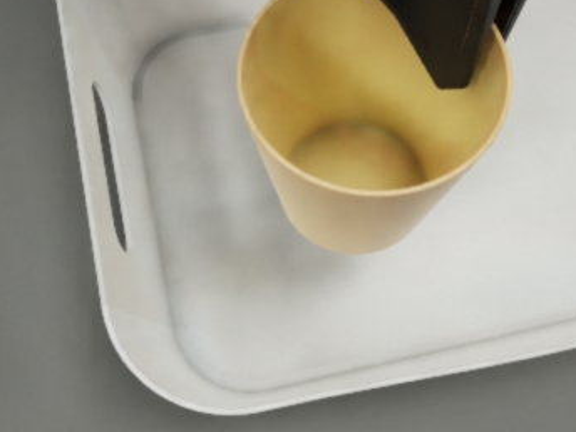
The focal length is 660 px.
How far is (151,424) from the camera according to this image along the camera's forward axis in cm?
27.4

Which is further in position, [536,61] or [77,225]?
[536,61]

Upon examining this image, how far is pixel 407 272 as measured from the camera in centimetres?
29.8

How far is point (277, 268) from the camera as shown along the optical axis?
29.7 cm

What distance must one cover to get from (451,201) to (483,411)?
95mm

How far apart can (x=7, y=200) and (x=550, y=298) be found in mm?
253

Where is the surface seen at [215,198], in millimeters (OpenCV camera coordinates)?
(-34, -8, 308)

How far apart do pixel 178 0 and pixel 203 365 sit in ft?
0.569

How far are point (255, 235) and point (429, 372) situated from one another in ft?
0.408

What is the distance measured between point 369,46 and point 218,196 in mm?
112

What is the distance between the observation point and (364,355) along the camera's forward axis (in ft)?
0.935

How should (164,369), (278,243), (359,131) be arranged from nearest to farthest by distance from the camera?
(164,369)
(359,131)
(278,243)

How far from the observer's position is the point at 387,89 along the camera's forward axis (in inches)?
9.57

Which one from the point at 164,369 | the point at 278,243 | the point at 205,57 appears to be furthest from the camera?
the point at 205,57

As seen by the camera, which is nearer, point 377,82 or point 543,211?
point 377,82

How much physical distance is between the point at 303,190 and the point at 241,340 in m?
0.122

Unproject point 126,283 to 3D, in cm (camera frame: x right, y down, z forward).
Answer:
(-5.7, 2.4, 23.1)

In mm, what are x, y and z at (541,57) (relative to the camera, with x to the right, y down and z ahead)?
(129, -80, 339)

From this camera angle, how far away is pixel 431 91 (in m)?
0.229

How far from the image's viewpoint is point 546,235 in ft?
1.006

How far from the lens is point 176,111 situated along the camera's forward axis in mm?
323

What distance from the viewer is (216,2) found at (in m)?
0.327
